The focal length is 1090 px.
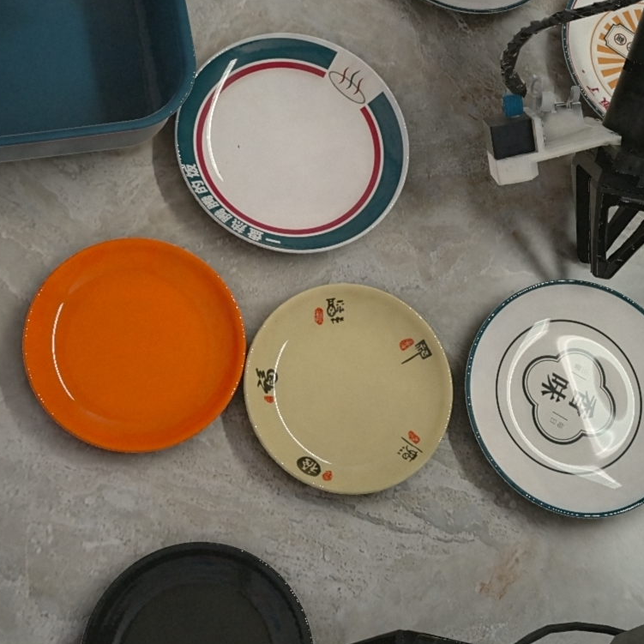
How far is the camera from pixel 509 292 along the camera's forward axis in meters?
0.843

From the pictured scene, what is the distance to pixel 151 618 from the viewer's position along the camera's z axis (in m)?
0.727

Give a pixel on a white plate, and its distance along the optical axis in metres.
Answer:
(568, 379), 0.828 metres

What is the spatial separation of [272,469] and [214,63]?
1.008ft

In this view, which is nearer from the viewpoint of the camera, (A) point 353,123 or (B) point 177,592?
(B) point 177,592

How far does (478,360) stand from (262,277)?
0.170 meters

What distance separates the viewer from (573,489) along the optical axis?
0.804 meters

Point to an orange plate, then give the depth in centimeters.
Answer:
(88, 355), 76.1 centimeters

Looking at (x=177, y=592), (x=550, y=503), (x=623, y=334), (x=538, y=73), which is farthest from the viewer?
(x=538, y=73)

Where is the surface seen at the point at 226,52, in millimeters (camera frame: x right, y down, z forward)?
(-72, -205, 824)

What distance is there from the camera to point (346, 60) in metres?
0.846

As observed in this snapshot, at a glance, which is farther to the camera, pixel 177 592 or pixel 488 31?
pixel 488 31

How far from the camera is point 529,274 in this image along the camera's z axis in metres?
0.850

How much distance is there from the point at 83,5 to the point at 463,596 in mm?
520

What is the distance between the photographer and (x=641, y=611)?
0.802m

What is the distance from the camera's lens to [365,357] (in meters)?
0.802

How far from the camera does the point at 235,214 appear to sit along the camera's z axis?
2.627ft

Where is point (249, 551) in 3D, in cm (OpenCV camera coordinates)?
(-5.0, 15.7, 75.5)

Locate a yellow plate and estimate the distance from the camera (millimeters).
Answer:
[328,352], 797 millimeters

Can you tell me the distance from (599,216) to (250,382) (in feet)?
0.911
